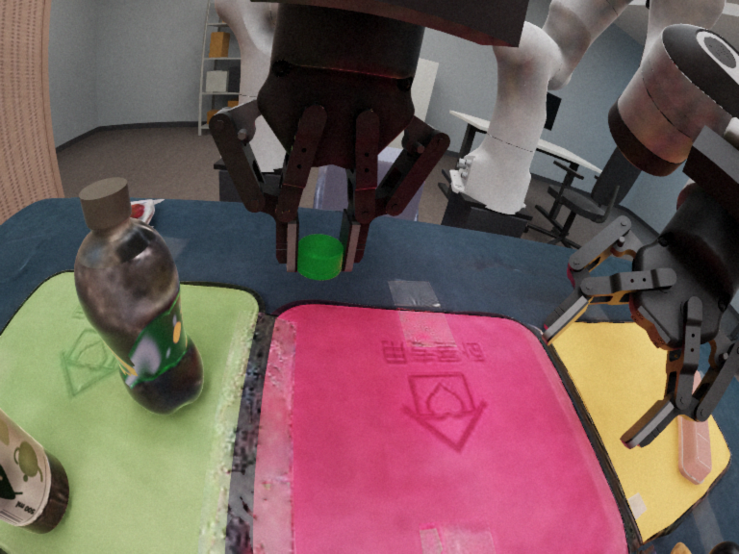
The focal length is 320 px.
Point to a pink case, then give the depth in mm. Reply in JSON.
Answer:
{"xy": [691, 436], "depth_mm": 197}

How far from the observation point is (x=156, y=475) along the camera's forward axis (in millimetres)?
147

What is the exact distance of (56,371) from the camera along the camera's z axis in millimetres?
170

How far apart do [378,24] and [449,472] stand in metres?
0.26

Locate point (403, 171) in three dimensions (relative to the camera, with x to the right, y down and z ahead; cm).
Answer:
(2.0, -6.2, 18.2)

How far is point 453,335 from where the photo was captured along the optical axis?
1.007ft

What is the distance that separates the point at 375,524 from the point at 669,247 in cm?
26.2

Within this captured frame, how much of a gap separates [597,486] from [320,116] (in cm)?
33.6

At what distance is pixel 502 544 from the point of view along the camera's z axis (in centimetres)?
14.8

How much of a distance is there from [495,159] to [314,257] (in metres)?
0.53

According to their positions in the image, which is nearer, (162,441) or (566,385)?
(162,441)

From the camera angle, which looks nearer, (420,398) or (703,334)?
(703,334)

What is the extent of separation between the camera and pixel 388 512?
165 mm

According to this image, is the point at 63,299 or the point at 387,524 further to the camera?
the point at 63,299

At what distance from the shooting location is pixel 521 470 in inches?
7.73

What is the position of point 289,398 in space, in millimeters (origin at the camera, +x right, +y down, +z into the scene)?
(-59, 90, 220)

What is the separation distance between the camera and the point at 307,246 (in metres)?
0.20

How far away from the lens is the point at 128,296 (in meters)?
0.12

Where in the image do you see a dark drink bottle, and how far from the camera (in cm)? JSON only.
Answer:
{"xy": [135, 265], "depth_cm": 12.1}
